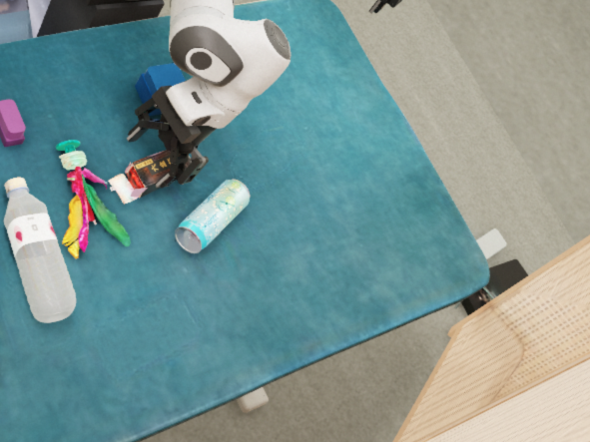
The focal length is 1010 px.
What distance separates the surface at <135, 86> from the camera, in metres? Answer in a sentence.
The camera is 1.79 metres from the surface at <135, 86>.
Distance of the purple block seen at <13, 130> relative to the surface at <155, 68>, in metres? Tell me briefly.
Best guess: 0.28 metres.
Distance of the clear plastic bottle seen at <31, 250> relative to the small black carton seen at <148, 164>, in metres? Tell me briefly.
About 0.28 metres, straight-line.
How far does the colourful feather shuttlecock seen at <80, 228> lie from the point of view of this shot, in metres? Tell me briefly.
Roughly 1.60 metres.
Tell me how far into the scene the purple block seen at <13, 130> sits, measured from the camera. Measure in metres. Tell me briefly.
Depth: 1.60 metres.
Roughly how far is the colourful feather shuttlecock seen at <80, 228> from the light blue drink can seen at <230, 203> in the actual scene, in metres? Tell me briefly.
Roughly 0.25 metres.
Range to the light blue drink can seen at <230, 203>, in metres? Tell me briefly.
Somewhere near 1.70 metres.
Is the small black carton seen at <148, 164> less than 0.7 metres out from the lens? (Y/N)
N
